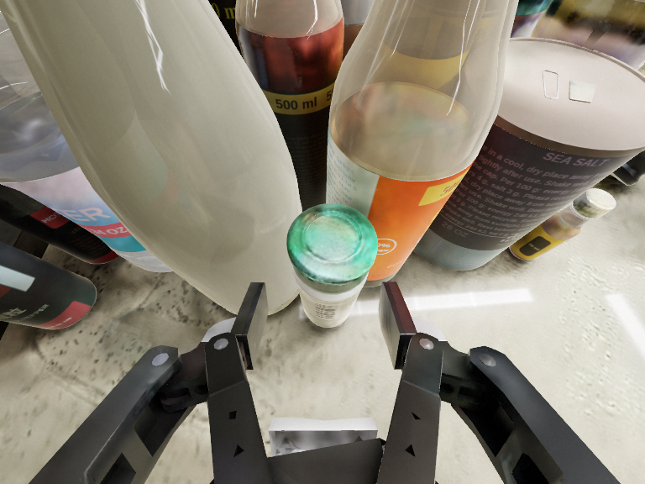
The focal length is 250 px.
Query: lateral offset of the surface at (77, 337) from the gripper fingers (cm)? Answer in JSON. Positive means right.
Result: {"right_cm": -19.2}
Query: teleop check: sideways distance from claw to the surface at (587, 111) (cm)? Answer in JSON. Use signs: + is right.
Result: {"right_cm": 12.7}
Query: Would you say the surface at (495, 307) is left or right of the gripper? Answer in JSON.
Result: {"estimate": "right"}
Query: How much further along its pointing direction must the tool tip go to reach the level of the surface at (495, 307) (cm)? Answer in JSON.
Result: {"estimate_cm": 4.7}
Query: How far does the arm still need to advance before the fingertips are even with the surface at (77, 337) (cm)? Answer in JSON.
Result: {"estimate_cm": 2.6}
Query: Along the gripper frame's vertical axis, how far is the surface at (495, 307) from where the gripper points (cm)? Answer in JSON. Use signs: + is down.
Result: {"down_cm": 5.4}
